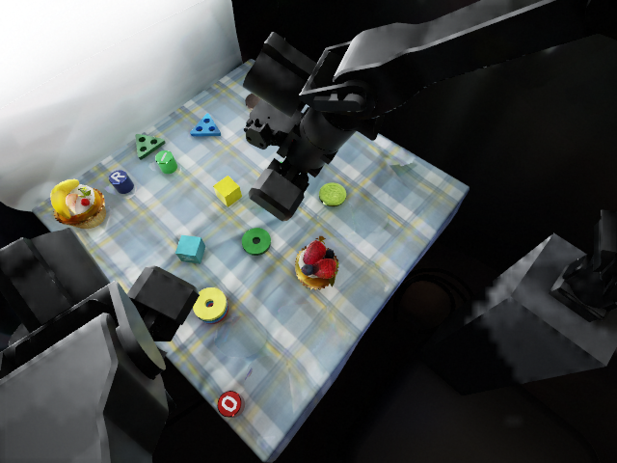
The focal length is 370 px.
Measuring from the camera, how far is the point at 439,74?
0.306 meters

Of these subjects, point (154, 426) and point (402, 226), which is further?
point (402, 226)

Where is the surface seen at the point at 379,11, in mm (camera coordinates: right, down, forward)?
(176, -546, 916)

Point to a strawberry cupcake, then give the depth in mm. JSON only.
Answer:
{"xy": [324, 267], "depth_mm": 472}

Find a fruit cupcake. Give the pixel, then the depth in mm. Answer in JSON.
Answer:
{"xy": [86, 210], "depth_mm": 537}

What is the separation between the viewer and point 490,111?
0.884 metres

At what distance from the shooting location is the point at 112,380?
0.534 feet

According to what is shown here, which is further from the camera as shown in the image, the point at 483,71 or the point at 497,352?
the point at 483,71

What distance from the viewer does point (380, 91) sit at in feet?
1.071

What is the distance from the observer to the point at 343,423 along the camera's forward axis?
1.116 m

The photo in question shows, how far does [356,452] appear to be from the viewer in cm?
87.4

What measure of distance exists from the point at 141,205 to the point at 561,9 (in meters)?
0.568

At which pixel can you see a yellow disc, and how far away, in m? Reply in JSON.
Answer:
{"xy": [210, 294], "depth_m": 0.500}

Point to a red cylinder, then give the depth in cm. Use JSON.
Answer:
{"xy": [226, 401], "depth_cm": 43.2}

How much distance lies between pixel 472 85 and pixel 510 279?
48.6 cm

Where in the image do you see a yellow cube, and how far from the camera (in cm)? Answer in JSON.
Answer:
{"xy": [222, 189], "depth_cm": 57.3}

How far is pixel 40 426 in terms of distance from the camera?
6.02 inches

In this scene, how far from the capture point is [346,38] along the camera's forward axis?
0.999 meters

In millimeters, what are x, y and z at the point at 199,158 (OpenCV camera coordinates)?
(-189, -126, 639)

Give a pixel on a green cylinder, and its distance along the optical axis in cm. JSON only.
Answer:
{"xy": [168, 159], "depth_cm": 60.1}

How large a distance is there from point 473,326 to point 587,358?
179 mm

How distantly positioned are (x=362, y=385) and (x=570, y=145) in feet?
2.833

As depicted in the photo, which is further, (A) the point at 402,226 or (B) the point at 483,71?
(B) the point at 483,71
